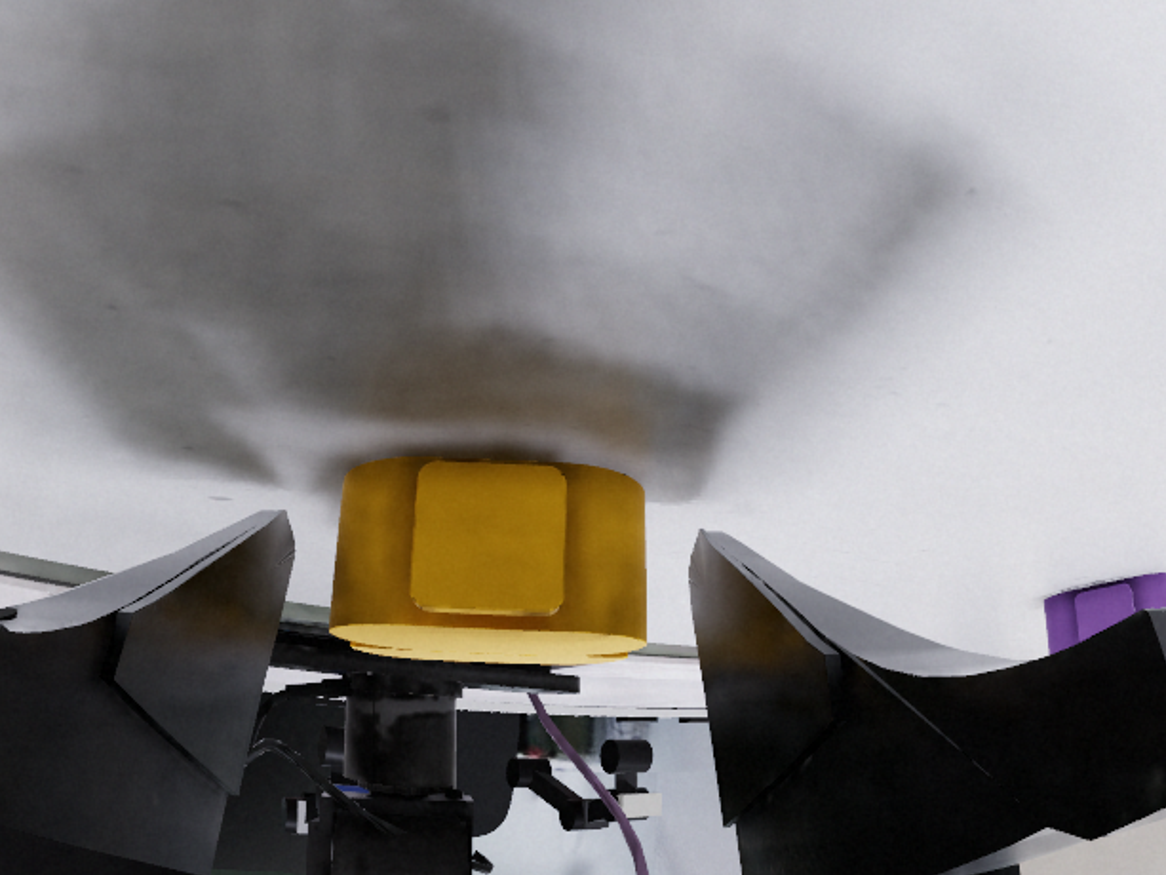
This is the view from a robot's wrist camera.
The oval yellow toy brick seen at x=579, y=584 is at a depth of 13.1 cm.
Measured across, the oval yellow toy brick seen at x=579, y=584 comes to 5.9 cm.
